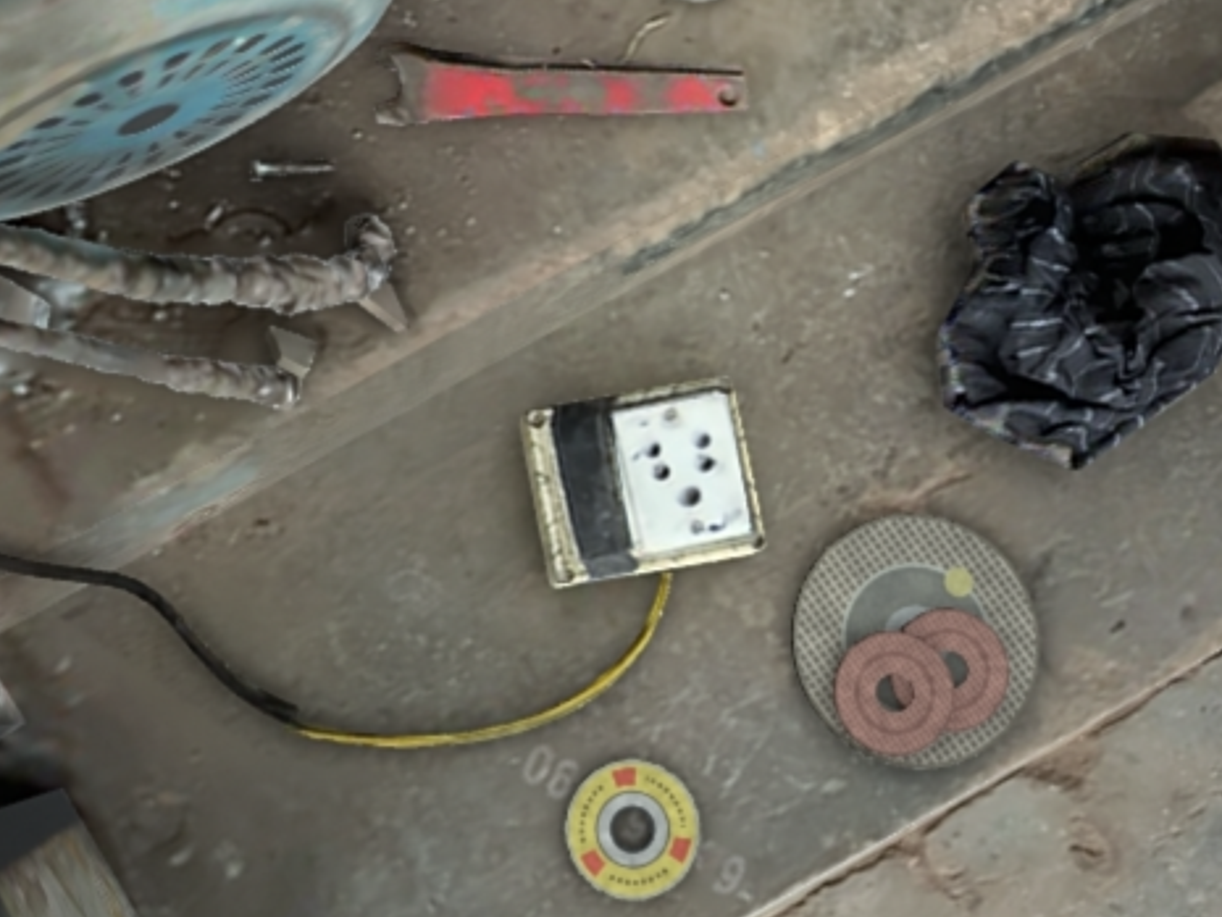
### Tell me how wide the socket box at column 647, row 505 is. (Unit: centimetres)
9.0 cm

